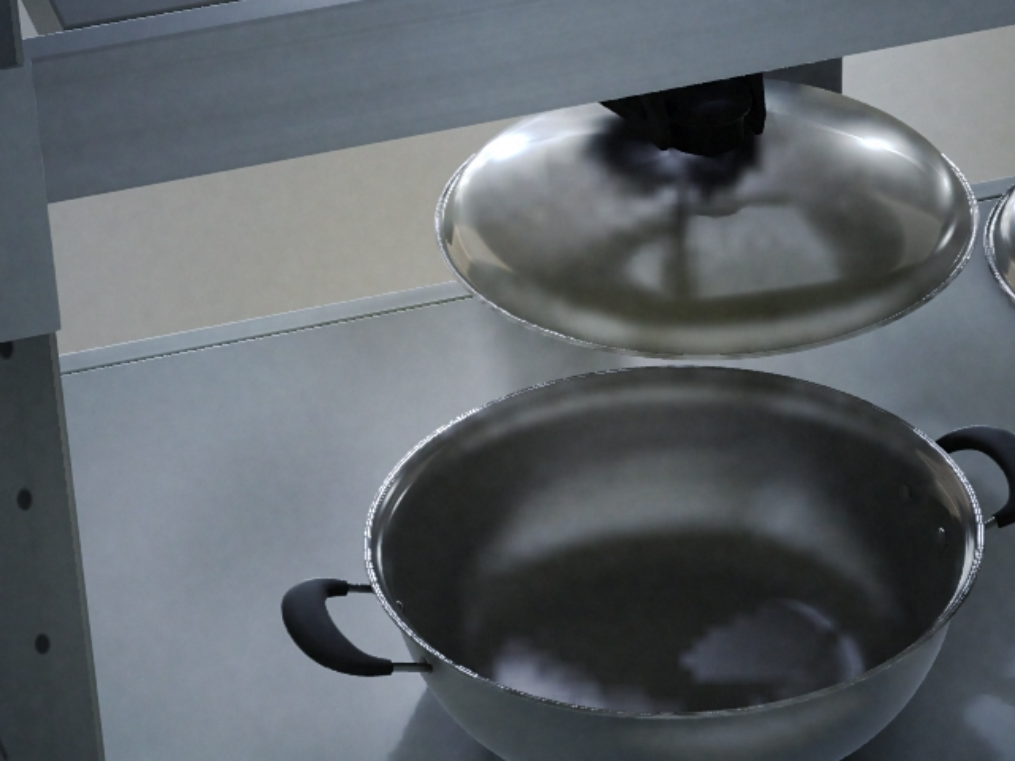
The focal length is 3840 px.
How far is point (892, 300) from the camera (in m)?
1.662
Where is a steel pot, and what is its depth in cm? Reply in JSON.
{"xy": [566, 638], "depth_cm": 164.3}
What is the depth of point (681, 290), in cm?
164.6
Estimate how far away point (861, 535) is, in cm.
166.5
